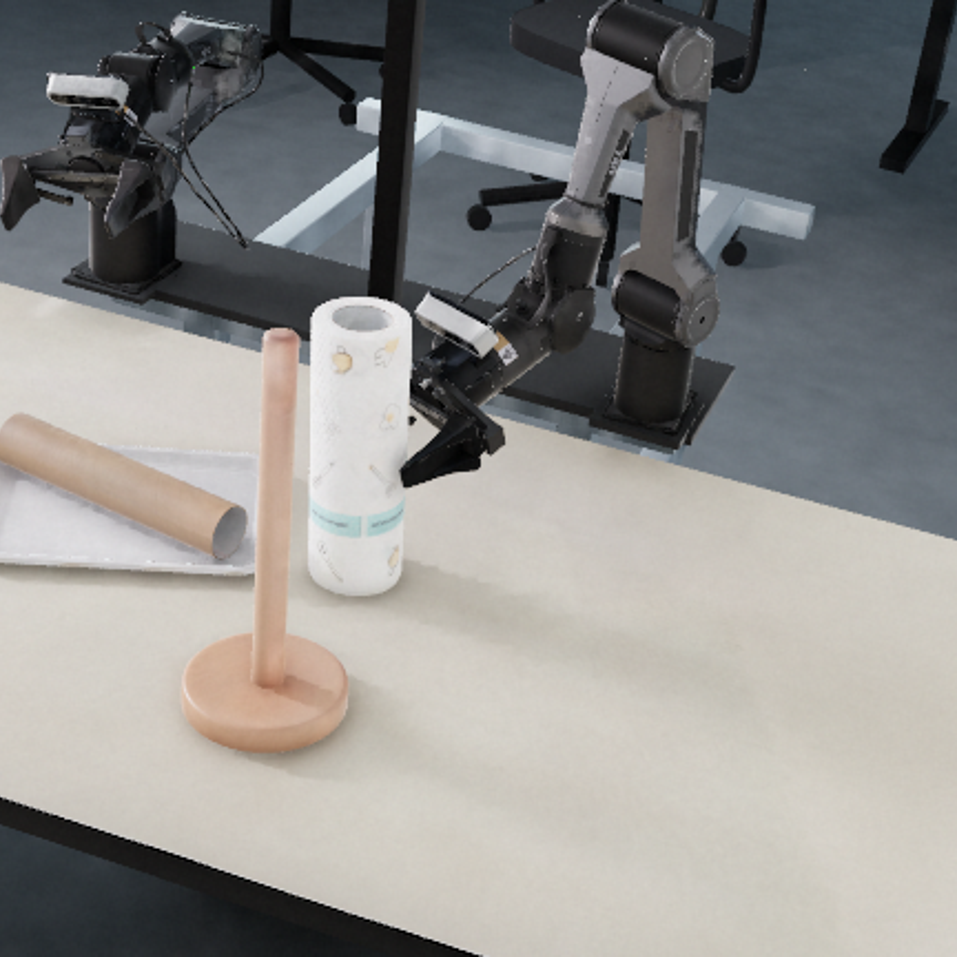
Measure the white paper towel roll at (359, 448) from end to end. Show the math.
Physical size ≈ 25.7 cm
Endpoints: (358, 595), (361, 297)
Apparent size = √((361 - 358)² + (595 - 297)²) = 298 px
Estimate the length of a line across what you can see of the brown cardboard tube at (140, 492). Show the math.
Physical size ≈ 24.7 cm
Endpoints: (0, 430), (243, 538)
Apparent size = √((243 - 0)² + (538 - 430)²) = 266 px
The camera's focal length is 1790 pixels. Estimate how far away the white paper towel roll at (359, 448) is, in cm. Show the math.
Distance from the camera = focal length × physical size / apparent size = 1790 × 25.7 / 298 = 154.4 cm
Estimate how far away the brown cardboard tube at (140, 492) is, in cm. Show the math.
Distance from the camera = focal length × physical size / apparent size = 1790 × 24.7 / 266 = 166.2 cm
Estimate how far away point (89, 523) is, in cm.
157.8
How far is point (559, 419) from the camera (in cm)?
188.7
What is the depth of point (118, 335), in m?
1.89
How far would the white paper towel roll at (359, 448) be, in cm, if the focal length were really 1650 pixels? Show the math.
Distance from the camera = focal length × physical size / apparent size = 1650 × 25.7 / 298 = 142.3 cm
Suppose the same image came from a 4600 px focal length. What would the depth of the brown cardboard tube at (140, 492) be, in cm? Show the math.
Distance from the camera = focal length × physical size / apparent size = 4600 × 24.7 / 266 = 427.1 cm
